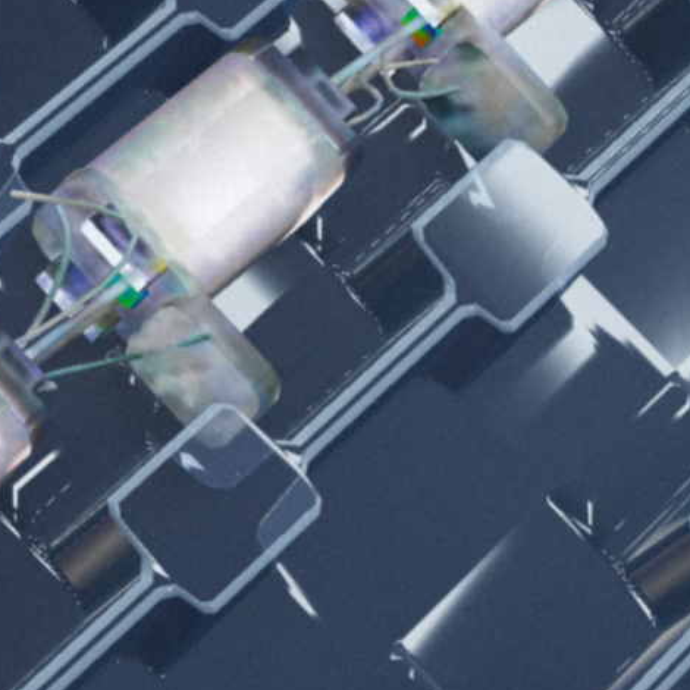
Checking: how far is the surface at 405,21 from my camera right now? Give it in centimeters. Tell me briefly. Looks like 82.6 cm.
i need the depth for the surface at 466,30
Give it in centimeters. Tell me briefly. About 82.1 cm.
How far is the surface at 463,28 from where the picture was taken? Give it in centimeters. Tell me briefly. 82.2 cm from the camera.
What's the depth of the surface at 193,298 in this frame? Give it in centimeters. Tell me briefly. 77.4 cm, roughly.
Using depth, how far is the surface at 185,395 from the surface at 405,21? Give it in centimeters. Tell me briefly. 7.7 cm
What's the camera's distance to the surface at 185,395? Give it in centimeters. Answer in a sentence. The surface at 185,395 sits about 78.2 cm away.
